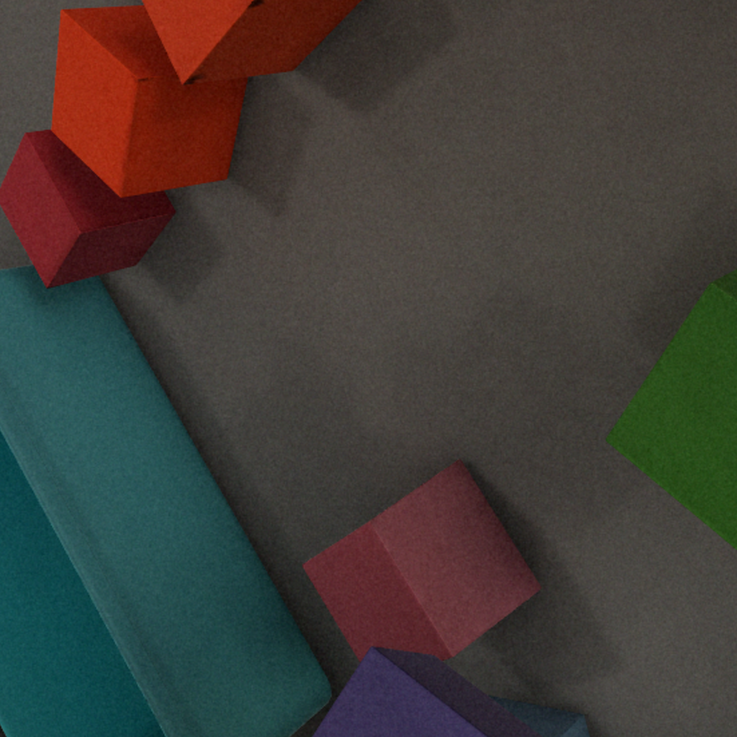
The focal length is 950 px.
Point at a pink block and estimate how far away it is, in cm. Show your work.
Position in the image: (451, 587)
Edges: (343, 633), (502, 526)
Size in pixels = √((502 - 343)² + (633 - 526)²) = 192 px
Real size ≈ 8.2 cm
Depth = focal length × real size / size in pixels = 950 × 8.2 / 192 = 40.6 cm
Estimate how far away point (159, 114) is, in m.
0.41
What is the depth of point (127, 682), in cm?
72.0
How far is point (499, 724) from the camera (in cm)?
22.6
